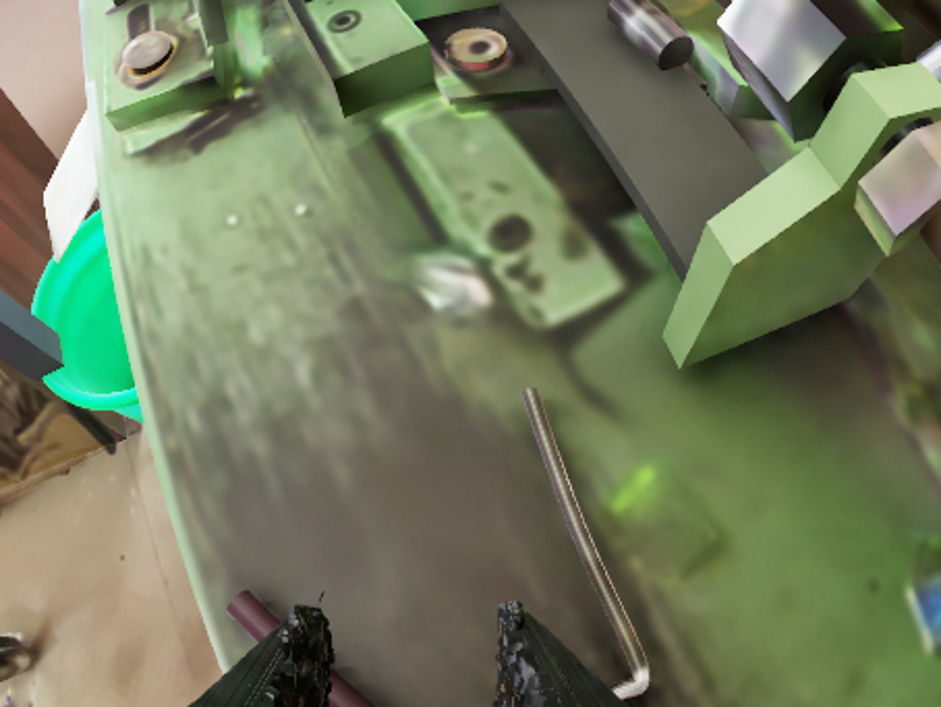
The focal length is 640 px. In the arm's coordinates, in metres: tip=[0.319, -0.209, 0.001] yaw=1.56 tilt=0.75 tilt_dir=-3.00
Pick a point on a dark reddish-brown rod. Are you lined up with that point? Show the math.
Dark reddish-brown rod: pixel (343, 703)
Where the gripper would land if it went straight down: (440, 634)
Error right in the picture ≈ -0.020 m
Error up in the picture ≈ -0.016 m
Picture right, in the arm's axes = (cos(yaw), sin(yaw)) = (cos(1.56), sin(1.56)) = (0.011, 1.000)
Picture up, in the arm's axes = (-sin(yaw), cos(yaw)) = (-1.000, 0.011)
Move = error right × picture right + error up × picture up = -0.020 × (0.011, 1.000) + (-0.016) × (-1.000, 0.011) = (0.016, -0.020) m
Target = tip + move = (0.319, -0.209) + (0.016, -0.020) = (0.335, -0.229) m
Length of the move = √(0.016² + (-0.020)²) = 0.026 m
Lined up (within 0.02 m)? 0.026 ≥ 0.02, so no
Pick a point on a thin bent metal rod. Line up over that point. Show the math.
Thin bent metal rod: pixel (593, 567)
Where the gripper would land if it went straight down: (440, 634)
Error right in the picture ≈ 0.034 m
Error up in the picture ≈ 0.013 m
Picture right, in the arm's axes = (cos(yaw), sin(yaw)) = (cos(1.56), sin(1.56)) = (0.011, 1.000)
Picture up, in the arm's axes = (-sin(yaw), cos(yaw)) = (-1.000, 0.011)
Move = error right × picture right + error up × picture up = 0.034 × (0.011, 1.000) + 0.013 × (-1.000, 0.011) = (-0.013, 0.034) m
Target = tip + move = (0.319, -0.209) + (-0.013, 0.034) = (0.306, -0.175) m
Length of the move = √((-0.013)² + 0.034²) = 0.036 m
Lined up before the move (within 0.02 m)? 0.036 ≥ 0.02, so no
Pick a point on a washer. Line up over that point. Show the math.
Washer: pixel (479, 50)
Where the gripper would land if it went straight down: (440, 634)
Error right in the picture ≈ 0.015 m
Error up in the picture ≈ 0.167 m
Picture right, in the arm's axes = (cos(yaw), sin(yaw)) = (cos(1.56), sin(1.56)) = (0.011, 1.000)
Picture up, in the arm's axes = (-sin(yaw), cos(yaw)) = (-1.000, 0.011)
Move = error right × picture right + error up × picture up = 0.015 × (0.011, 1.000) + 0.167 × (-1.000, 0.011) = (-0.167, 0.017) m
Target = tip + move = (0.319, -0.209) + (-0.167, 0.017) = (0.152, -0.192) m
Length of the move = √((-0.167)² + 0.017²) = 0.168 m
Lined up before the move (within 0.02 m)? 0.168 ≥ 0.02, so no
